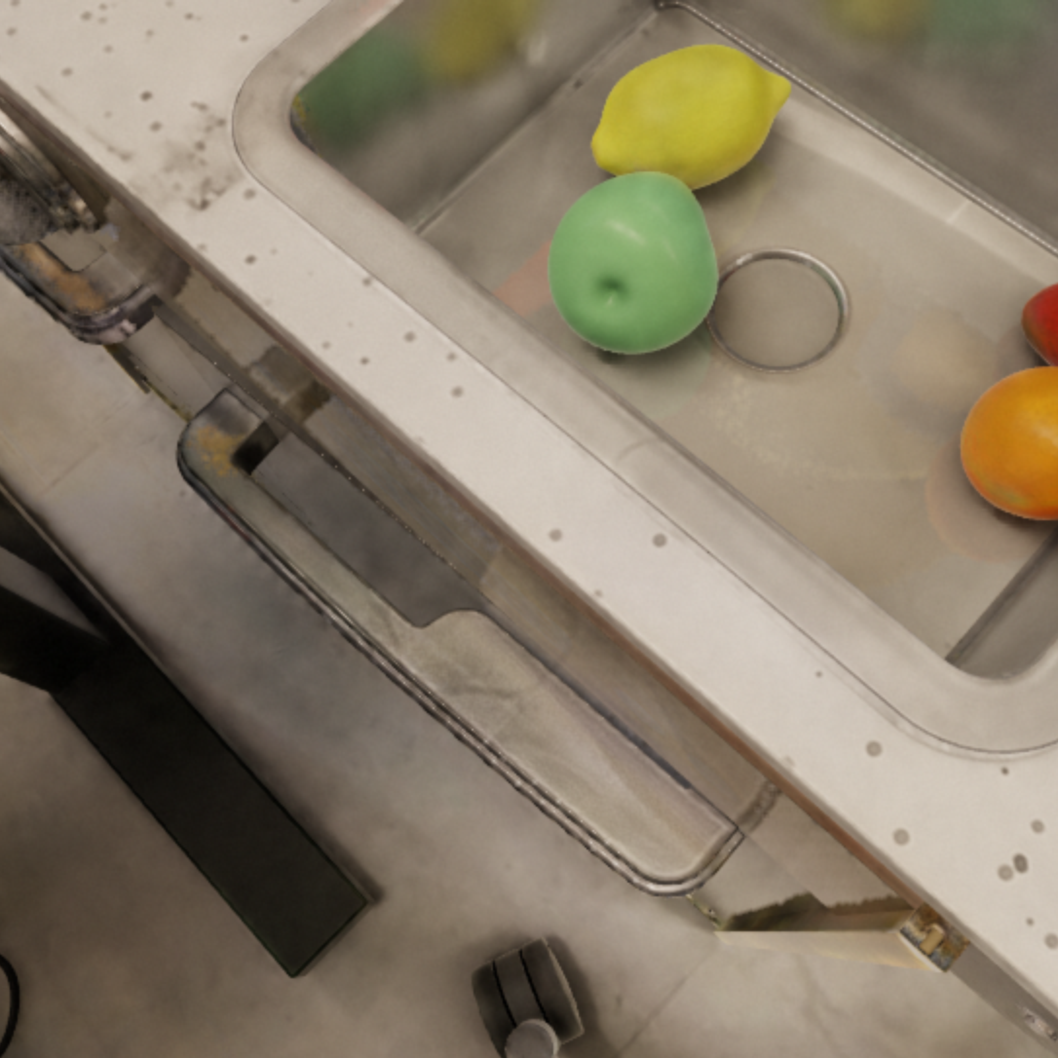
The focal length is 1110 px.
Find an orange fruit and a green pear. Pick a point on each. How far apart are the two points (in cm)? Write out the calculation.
Orange fruit: pixel (1053, 431), depth ≈ 27.4 cm
Green pear: pixel (653, 283), depth ≈ 29.2 cm
Gap across the image ≈ 10.6 cm
Depth gap = 29.2 − 27.4 = 1.8 cm
Total distance = √(gap across the image² + depth gap²) = √(10.6² + 1.8²) = 10.8 cm
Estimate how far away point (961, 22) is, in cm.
30.4
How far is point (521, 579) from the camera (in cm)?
27.1
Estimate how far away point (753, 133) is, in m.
0.322
